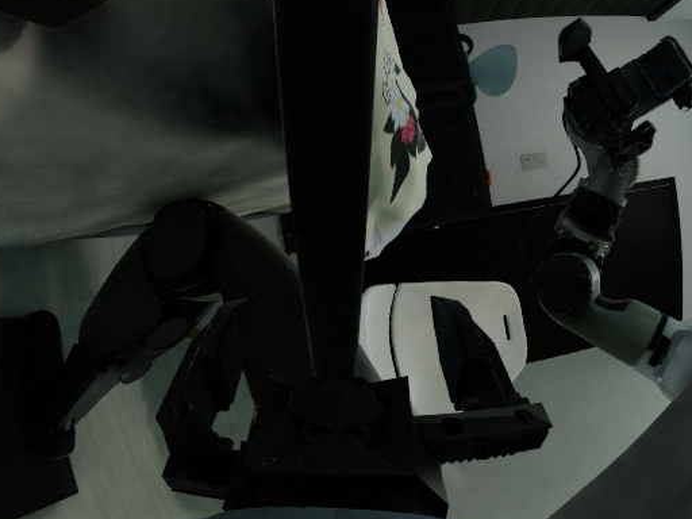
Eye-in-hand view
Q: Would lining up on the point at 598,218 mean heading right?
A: yes
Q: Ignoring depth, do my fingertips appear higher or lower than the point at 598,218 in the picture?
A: lower
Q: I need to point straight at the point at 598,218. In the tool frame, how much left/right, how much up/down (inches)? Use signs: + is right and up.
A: (10.1, -1.2)
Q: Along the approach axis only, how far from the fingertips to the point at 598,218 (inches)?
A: 6.7
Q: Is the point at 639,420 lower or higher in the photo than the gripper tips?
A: lower
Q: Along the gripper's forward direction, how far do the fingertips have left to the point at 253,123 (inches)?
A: 2.4
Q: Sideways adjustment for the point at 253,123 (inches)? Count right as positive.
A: -1.9
